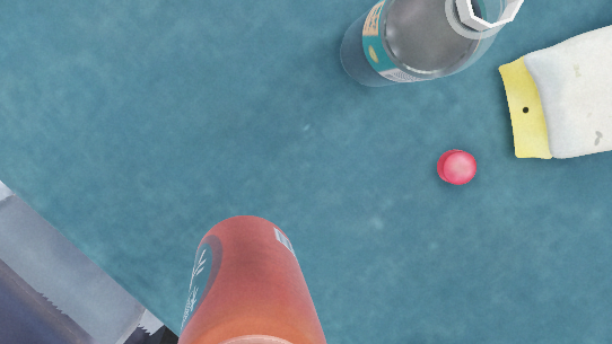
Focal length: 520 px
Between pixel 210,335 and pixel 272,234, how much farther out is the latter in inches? 4.2
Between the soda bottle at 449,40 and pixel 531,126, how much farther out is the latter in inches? 8.4
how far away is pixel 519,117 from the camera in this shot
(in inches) 18.9
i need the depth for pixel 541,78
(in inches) 18.3
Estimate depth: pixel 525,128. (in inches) 18.9
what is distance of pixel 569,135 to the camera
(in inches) 18.4
